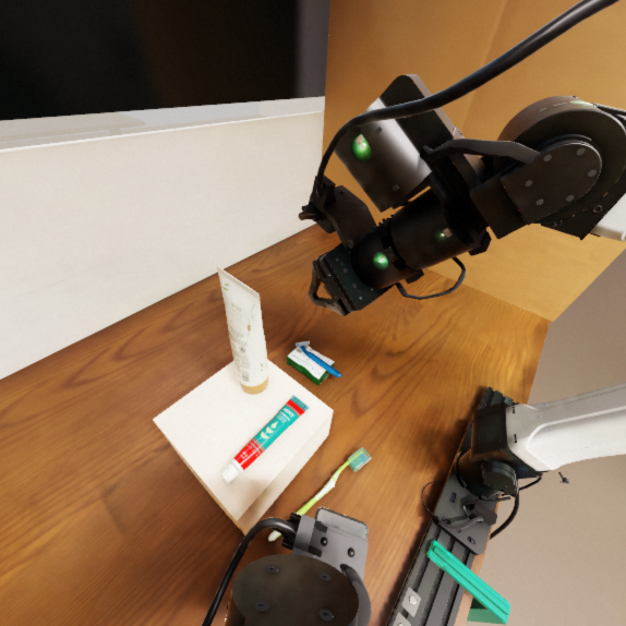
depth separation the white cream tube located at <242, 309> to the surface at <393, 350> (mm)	312
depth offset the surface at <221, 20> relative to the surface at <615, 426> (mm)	365
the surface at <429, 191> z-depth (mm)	210
